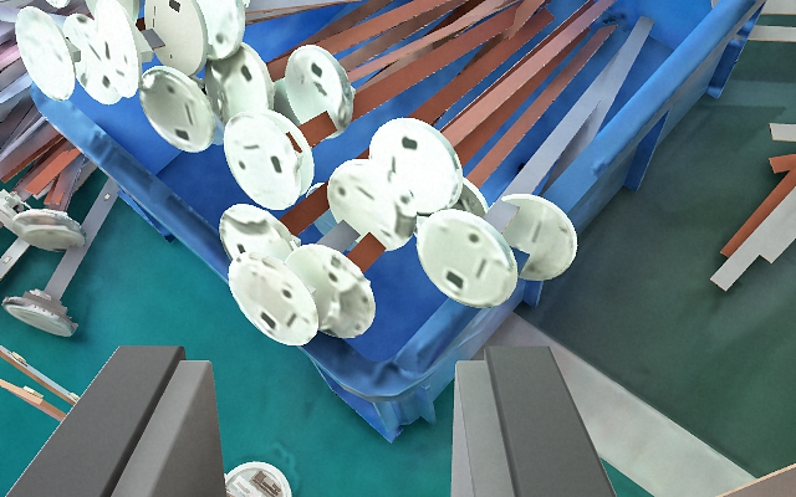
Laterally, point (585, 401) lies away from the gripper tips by 10.9 centimetres to the right.
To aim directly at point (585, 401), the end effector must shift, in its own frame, down.
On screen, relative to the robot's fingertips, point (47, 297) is higher.
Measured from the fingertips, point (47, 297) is 41.4 centimetres away.
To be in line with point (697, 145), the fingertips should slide 19.5 centimetres to the right.
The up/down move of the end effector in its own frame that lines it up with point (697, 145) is 7.1 centimetres down.
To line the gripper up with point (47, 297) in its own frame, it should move 20.0 centimetres to the left and 14.5 centimetres down.
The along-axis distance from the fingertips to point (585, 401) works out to 28.3 centimetres.
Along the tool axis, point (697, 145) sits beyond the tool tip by 39.8 centimetres.
